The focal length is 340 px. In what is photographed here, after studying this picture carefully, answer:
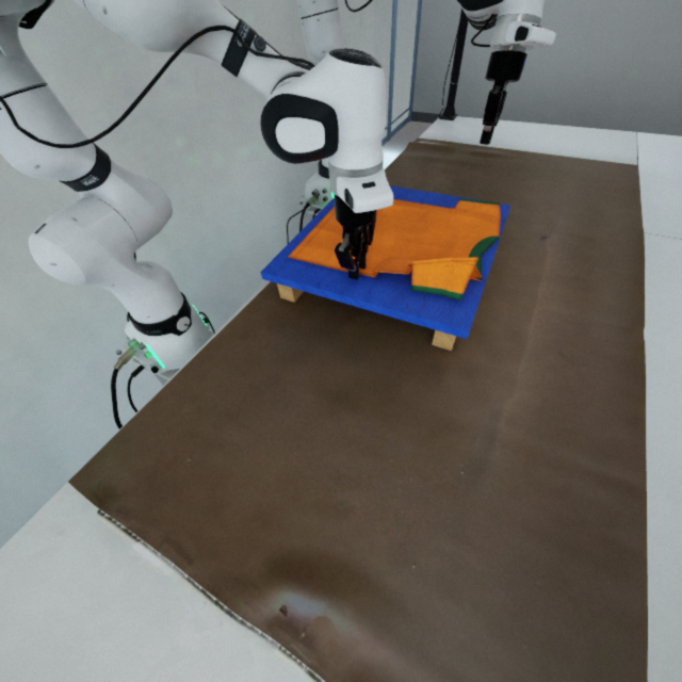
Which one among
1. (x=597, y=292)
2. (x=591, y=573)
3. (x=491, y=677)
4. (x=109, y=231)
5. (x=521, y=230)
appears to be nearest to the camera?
(x=491, y=677)

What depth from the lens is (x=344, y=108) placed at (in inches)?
17.95

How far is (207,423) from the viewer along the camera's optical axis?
0.606 meters

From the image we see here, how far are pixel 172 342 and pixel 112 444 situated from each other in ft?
0.820

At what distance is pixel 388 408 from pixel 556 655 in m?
0.361

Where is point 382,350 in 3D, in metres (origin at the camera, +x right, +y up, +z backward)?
(0.084, -0.018, -0.694)

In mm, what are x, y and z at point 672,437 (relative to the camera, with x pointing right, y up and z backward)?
(528, -153, -541)

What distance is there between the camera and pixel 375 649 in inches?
15.62

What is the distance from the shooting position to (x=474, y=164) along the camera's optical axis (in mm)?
1229

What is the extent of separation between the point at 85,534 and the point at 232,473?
0.219m

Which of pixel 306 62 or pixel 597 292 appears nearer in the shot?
pixel 306 62

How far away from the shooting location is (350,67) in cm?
42.7

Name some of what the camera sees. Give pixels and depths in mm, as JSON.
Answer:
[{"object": "shirt", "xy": [435, 231], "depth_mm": 801}, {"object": "board", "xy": [392, 295], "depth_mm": 671}]

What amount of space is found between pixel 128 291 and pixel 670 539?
0.930m

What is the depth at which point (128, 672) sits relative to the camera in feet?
1.313

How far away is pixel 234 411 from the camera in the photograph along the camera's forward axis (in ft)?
2.030

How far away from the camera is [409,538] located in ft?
1.551

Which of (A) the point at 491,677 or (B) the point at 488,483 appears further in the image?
(B) the point at 488,483
